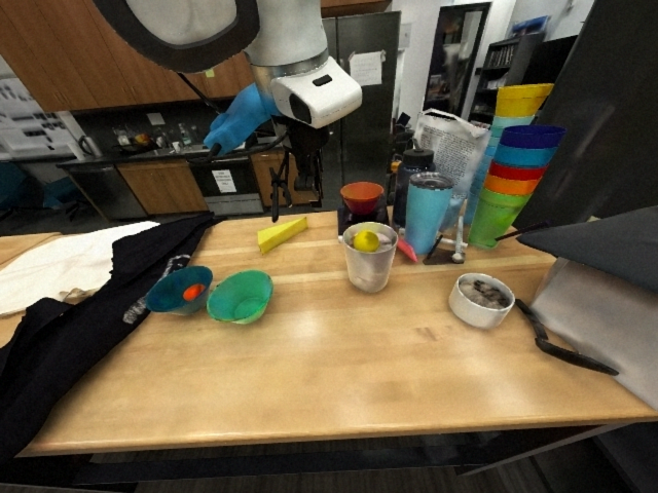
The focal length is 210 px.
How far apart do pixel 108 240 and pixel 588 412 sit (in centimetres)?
116.3

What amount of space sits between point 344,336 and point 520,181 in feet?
1.441

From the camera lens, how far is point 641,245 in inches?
9.53

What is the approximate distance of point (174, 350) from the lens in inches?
14.55

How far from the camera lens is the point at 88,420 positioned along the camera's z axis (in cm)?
29.7

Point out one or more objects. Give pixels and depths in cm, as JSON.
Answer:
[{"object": "beige cup", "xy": [374, 277], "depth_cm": 39.4}, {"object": "black shirt", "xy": [47, 361], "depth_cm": 34.3}, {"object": "orange bowl", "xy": [366, 192], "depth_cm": 63.3}, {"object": "green bowl", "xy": [225, 303], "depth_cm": 41.1}, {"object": "dark blue bowl", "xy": [165, 289], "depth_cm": 43.7}]

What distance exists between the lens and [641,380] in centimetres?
25.9

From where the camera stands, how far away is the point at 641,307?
0.801 ft

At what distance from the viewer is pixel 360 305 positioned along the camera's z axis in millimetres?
412

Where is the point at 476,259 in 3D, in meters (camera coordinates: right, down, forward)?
(0.348, 0.030, 0.485)

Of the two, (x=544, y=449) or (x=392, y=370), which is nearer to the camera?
(x=392, y=370)

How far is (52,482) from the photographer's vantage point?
673 mm

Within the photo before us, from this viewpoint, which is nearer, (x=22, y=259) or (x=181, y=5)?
(x=181, y=5)

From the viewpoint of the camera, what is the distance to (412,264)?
1.607 ft

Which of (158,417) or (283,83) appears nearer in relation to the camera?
(283,83)

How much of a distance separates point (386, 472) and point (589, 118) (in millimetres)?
1472

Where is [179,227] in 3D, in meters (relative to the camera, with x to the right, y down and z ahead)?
(-0.498, -0.063, 0.685)

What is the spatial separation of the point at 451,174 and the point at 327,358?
0.493 meters
